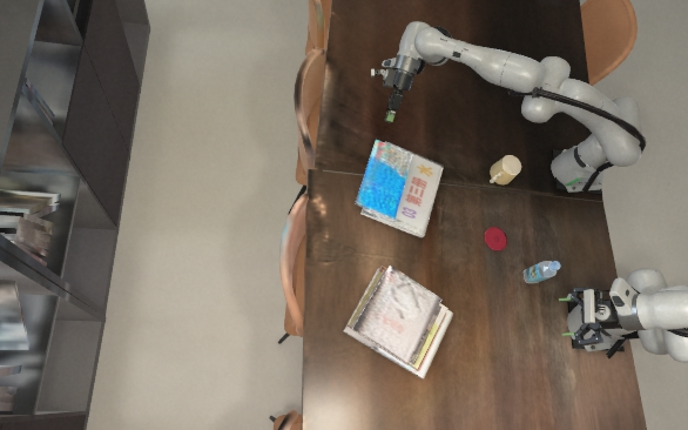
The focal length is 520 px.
Q1. Could you estimate how far the surface at <591, 20> is from the camera, in feet?
A1. 8.6 feet

Q2. Find how much deeper the surface at <319, 78> is than the blue magazine at pixel <382, 183> in this image. In feet, please.
A2. 1.1 feet

Q3. What depth would a depth sensor at the camera report for the white book at pixel <411, 219>, in feet?
A3. 6.0 feet

Q4. How far is it from the blue magazine at pixel <382, 183> over to the white book at pixel <411, 219>, in feet?
A4. 0.5 feet

Q5. Taking the surface at <649, 336> as the closer one, how much farther is the surface at <417, 156>, in feet?
A5. 1.4 feet

Q6. Does the surface at <287, 244> lie beyond 2.8 feet of the camera? Answer yes or no.
A6. yes

